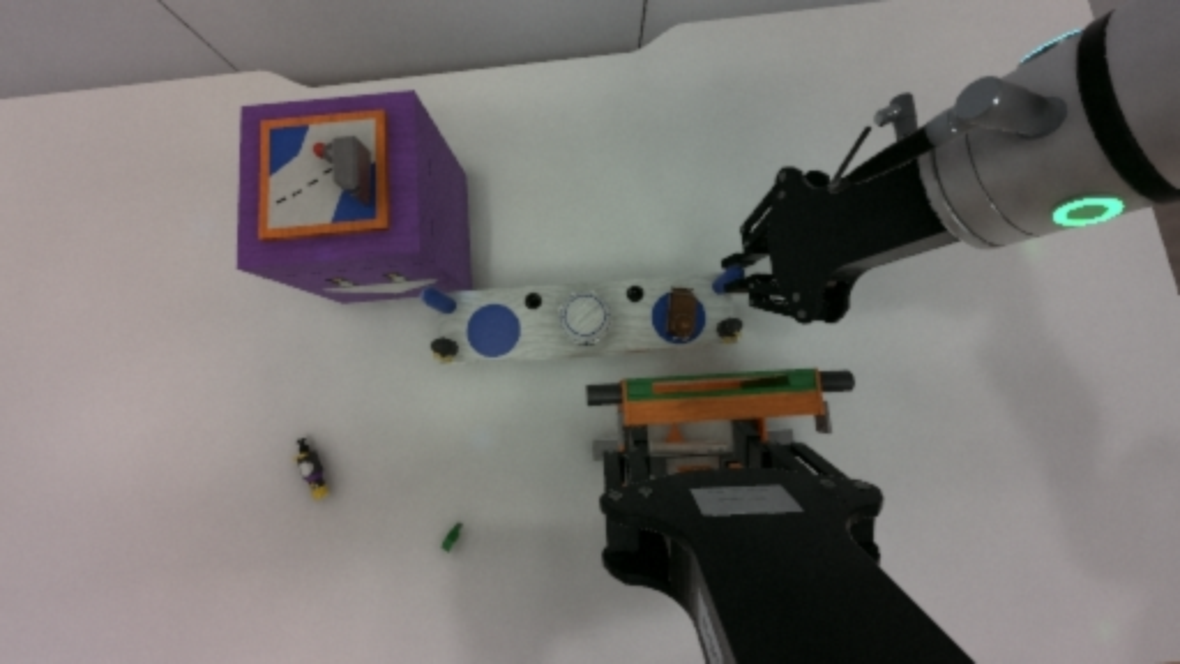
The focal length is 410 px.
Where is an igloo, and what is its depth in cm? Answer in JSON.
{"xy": [584, 321], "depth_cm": 28.5}
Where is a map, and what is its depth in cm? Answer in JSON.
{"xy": [289, 144], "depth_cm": 26.0}
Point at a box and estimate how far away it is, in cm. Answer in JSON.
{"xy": [434, 236], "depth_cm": 28.2}
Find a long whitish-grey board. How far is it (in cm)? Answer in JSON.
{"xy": [496, 335], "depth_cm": 31.5}
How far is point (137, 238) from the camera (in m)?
0.376
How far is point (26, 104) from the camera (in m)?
0.396
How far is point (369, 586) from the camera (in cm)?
33.3
